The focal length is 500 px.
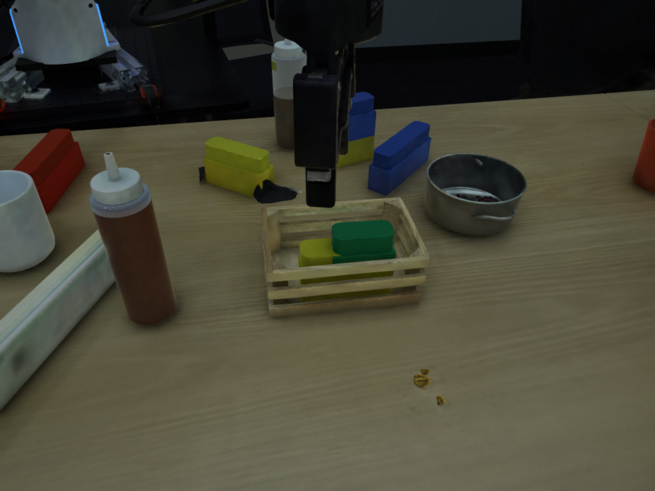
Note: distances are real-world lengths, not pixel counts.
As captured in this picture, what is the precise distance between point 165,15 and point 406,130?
0.505 m

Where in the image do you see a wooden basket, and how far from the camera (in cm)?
[284, 269], 47.0 cm

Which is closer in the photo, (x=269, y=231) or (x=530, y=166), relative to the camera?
(x=269, y=231)

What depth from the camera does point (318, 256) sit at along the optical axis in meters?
0.482

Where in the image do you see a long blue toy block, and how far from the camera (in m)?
(403, 148), 0.675 m

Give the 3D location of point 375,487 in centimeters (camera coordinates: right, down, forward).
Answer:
(3.6, 17.9, 37.0)

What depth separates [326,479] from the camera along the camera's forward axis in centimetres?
37.4

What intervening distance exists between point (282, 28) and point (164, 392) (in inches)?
12.17

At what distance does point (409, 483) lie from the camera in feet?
1.225

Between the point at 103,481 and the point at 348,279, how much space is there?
0.883ft

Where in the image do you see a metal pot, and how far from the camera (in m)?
(505, 181), 0.657 m

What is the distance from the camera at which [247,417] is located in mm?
414

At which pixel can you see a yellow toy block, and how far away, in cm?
(228, 165), 66.5 cm

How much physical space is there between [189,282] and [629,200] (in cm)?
58.9

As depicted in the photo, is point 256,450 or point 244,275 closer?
point 256,450

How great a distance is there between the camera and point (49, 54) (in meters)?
0.895

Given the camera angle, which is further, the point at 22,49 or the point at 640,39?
the point at 640,39

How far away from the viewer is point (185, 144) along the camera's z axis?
793 mm

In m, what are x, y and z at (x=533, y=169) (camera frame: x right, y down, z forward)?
(0.307, -0.113, 0.747)

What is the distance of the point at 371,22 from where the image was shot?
32.6cm

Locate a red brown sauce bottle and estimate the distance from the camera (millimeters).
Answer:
(146, 274), 451 millimeters

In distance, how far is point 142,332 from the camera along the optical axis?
1.592ft
